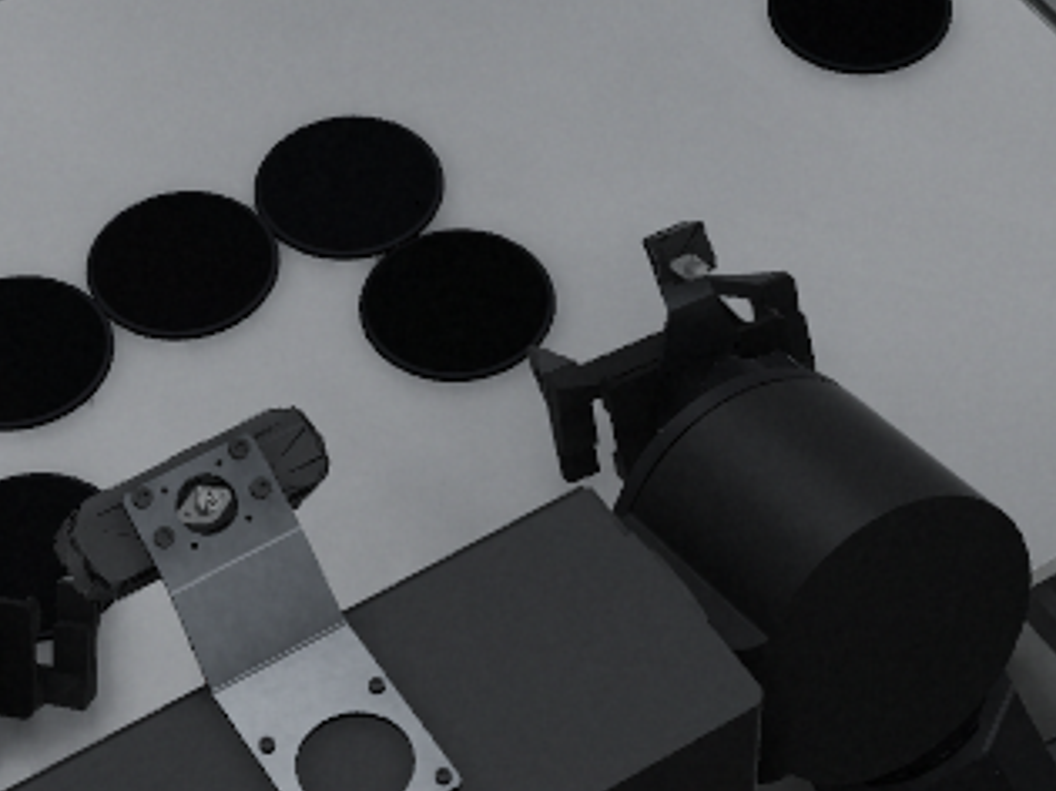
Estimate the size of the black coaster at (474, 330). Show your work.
Actual size ≈ 11.3 cm
Edges: (358, 305), (556, 305)
Size in pixels = 556 − 358 = 198 px
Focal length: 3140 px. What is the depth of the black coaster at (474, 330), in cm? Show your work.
Depth = focal length × actual size / size in pixels = 3140 × 11.3 / 198 = 179.2 cm
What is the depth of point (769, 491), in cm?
110.3
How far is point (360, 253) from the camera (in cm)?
182.3
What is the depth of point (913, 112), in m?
1.880
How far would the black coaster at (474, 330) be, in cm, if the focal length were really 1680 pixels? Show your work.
Depth = focal length × actual size / size in pixels = 1680 × 11.3 / 198 = 95.9 cm
